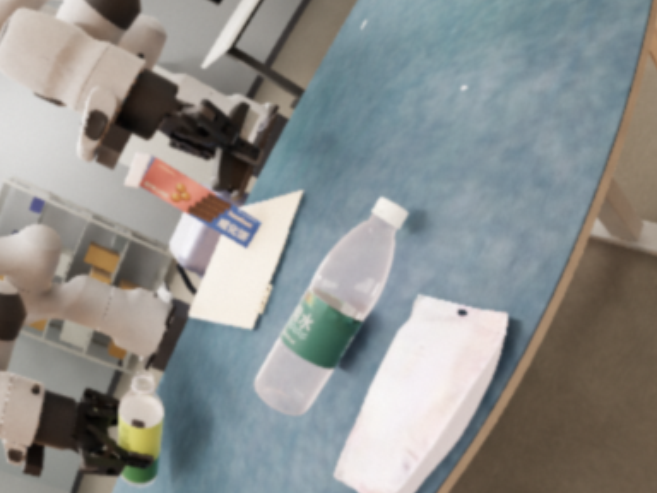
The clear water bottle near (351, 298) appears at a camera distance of 41.2 centimetres.
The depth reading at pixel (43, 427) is 47.5 centimetres.
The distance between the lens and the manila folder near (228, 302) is 73.8 centimetres.
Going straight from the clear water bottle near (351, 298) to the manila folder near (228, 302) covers 37.5 centimetres.
